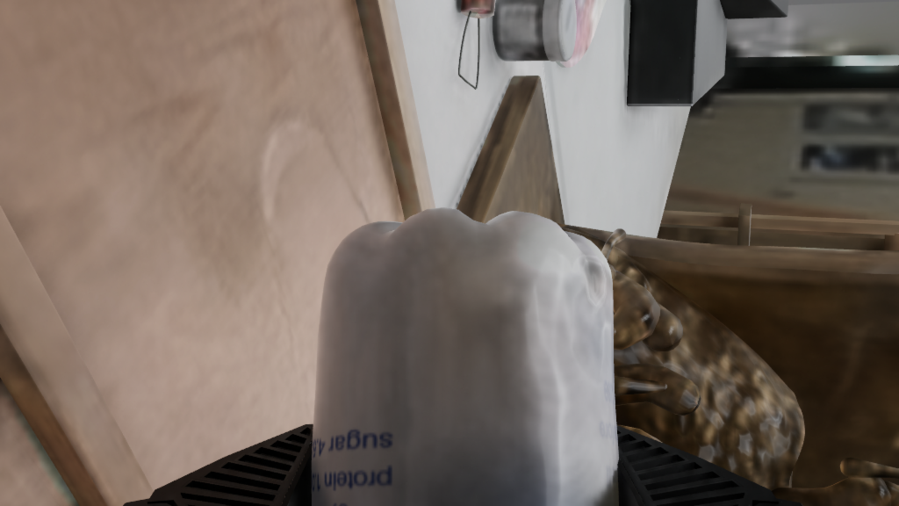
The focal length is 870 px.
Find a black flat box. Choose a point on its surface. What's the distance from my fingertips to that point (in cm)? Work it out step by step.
Where the fingertips would meet: at (459, 472), depth ≈ 20.2 cm
Black flat box: at (657, 61), depth ≈ 122.9 cm
Forward = object depth - fingertip depth = 122.9 - 20.2 = 102.7 cm
Right of the fingertips ≈ 29.1 cm
Down from the fingertips ≈ -32.3 cm
Straight-line distance = √(forward² + right² + down²) = √(102.7² + 29.1² + (-32.3)²) = 111.5 cm
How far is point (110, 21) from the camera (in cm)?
30.5
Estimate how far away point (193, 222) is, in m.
0.355
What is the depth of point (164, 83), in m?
0.333
